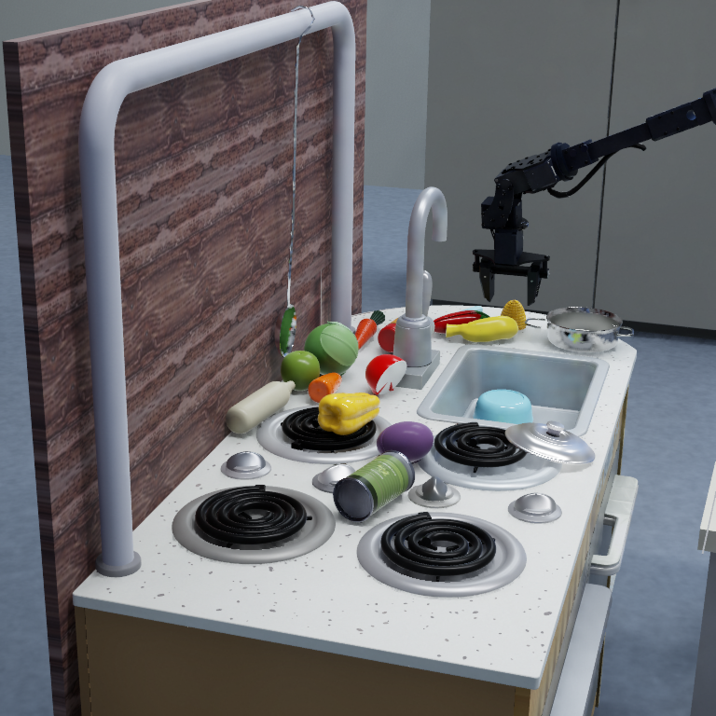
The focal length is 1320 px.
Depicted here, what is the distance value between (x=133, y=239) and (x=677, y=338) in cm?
236.0

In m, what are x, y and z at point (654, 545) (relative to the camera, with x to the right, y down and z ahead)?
(0.515, 0.326, 2.281)

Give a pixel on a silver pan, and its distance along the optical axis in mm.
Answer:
[573,330], 1680 mm

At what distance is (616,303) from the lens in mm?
3279

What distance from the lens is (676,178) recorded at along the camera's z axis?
3.134m

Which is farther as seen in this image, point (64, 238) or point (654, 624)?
point (654, 624)

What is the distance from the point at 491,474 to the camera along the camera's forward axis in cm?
134.8

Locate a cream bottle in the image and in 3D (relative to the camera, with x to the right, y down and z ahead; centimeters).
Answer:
[245, 416], at (-12.1, 6.3, 141.8)

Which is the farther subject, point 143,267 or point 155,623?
point 143,267

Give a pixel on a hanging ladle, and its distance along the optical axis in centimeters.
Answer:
(282,331), 157.3 centimeters

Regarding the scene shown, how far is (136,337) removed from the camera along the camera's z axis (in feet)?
3.912

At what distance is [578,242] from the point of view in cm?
325.7

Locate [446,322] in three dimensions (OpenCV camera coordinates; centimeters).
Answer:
(11.6, -4.7, 173.9)

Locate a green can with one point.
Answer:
[383, 487]

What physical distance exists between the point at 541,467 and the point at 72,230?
1.846 feet

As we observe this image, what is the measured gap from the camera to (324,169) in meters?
1.671

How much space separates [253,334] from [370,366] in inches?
5.71

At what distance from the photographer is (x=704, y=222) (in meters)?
3.149

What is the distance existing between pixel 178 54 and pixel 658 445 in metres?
1.785

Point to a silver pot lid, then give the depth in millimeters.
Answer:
[552,445], 1366 millimeters

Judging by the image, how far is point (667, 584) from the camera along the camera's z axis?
2.159 m

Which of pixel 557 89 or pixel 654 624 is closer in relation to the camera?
pixel 654 624
